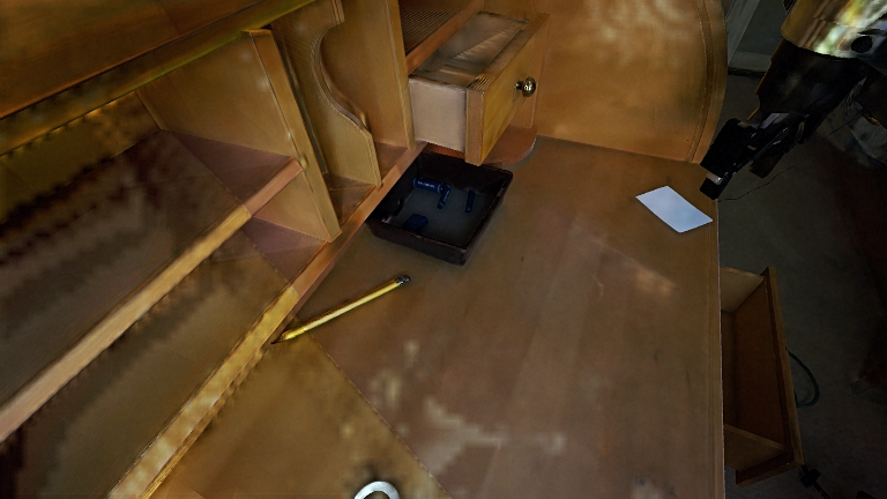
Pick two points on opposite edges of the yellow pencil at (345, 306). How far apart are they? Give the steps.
True size: about 17.8 cm
Edge pixels: (271, 343), (409, 276)
Apparent size = sqrt((409 - 271)^2 + (343 - 276)^2) = 153 px
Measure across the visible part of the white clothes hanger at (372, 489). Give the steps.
True size: about 3.2 cm
Edge pixels: (359, 489), (396, 489)
Apparent size = 396 - 359 = 37 px
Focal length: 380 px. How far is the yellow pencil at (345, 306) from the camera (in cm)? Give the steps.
Depth = focal length * true size / apparent size = 380 * 17.8 / 153 = 44.2 cm
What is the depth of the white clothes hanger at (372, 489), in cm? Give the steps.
Depth = focal length * true size / apparent size = 380 * 3.2 / 37 = 32.9 cm
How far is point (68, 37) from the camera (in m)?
0.098
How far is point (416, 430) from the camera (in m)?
0.368
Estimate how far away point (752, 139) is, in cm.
38.2
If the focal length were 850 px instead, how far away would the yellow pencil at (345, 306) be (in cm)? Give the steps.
Depth = focal length * true size / apparent size = 850 * 17.8 / 153 = 98.9 cm
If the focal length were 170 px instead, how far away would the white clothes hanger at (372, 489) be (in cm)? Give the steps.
Depth = focal length * true size / apparent size = 170 * 3.2 / 37 = 14.7 cm
